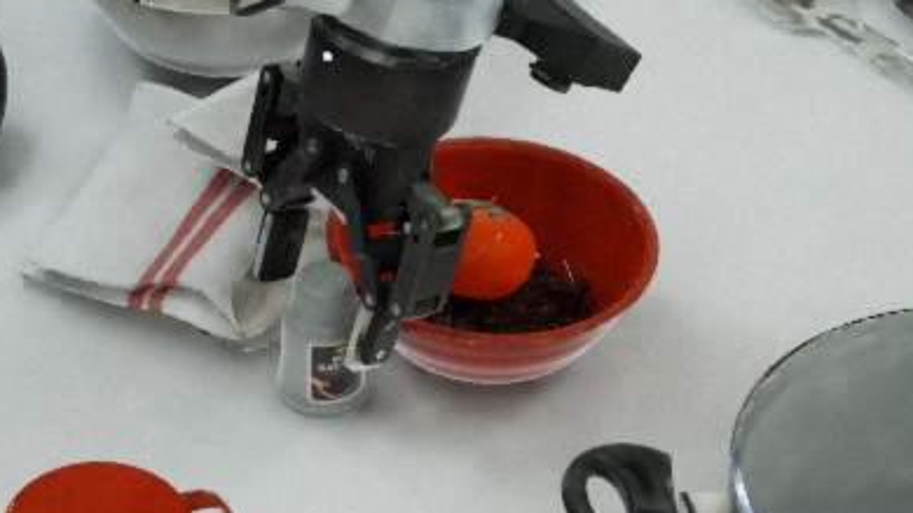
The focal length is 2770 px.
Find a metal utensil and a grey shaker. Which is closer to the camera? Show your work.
Metal utensil: at (778, 3), depth ≈ 161.4 cm
Grey shaker: at (303, 387), depth ≈ 132.4 cm
Depths: 132.4 < 161.4
Answer: grey shaker
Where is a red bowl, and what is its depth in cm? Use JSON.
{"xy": [607, 247], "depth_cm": 139.6}
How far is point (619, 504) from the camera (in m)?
1.30
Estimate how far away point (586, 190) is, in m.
1.40
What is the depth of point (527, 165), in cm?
141.1
